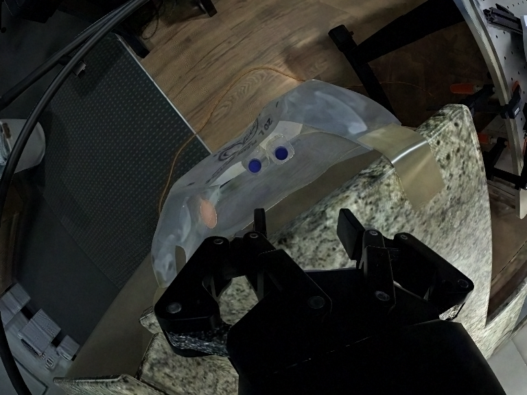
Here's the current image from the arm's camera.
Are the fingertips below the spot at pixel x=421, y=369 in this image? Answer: No.
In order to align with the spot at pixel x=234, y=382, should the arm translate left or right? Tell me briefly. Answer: Should be left.
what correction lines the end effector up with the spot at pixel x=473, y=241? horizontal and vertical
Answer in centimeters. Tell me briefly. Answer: Adjust 25.7 centimeters to the right and 5.5 centimeters down.
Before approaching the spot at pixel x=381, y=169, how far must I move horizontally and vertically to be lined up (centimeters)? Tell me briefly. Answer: Adjust 8.0 centimeters to the right and 3.3 centimeters up.
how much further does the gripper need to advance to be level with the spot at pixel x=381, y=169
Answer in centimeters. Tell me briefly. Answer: The spot at pixel x=381, y=169 is 2.9 centimeters ahead.
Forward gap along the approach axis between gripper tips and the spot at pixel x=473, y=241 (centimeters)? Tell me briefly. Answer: Estimated 1.7 centimeters.
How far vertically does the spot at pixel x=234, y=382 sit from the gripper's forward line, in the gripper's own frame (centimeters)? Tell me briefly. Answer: Estimate: 32.8 centimeters down.
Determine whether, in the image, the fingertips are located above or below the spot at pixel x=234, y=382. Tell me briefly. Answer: The fingertips appear above the spot at pixel x=234, y=382 in the image.
